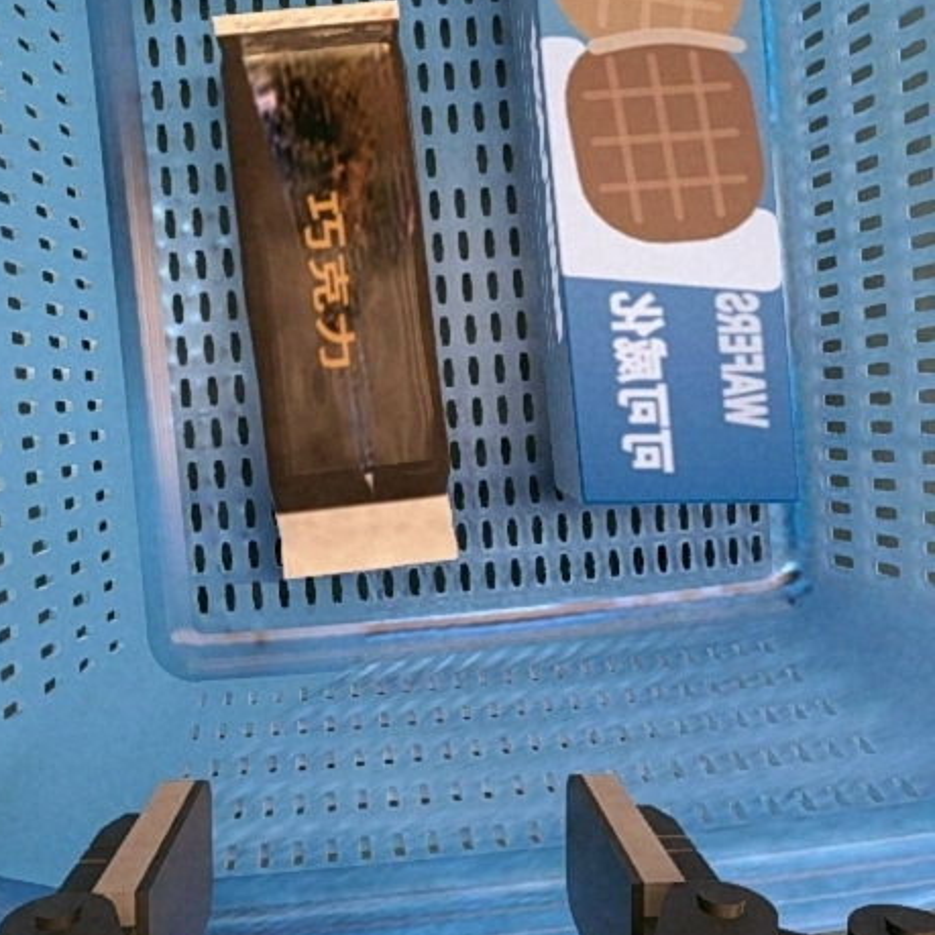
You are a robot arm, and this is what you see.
**Question:** Could you tell me how far to the left or right the surface at (821, 569) is from the fingers, in centimetres?
**Answer:** My estimate is 12.5 centimeters right.

**Question:** how far is the blue cookie box near (648, 359) off the gripper line vertically in the hand cam
Answer in centimetres.
**Answer:** That's 7.9 centimeters up, gripper frame.

**Question:** Does reaching the blue cookie box near (648, 359) mean moving the hand left or right?
**Answer:** Easy: right.

**Question:** How much left-right adjustment before the fingers are lined up with the dark brown package near (337, 243), in centimetres?
**Answer:** From here, 1.2 centimeters left.

**Question:** Is the surface at (438, 102) sitting left or right of the fingertips?
**Answer:** I'd say right.

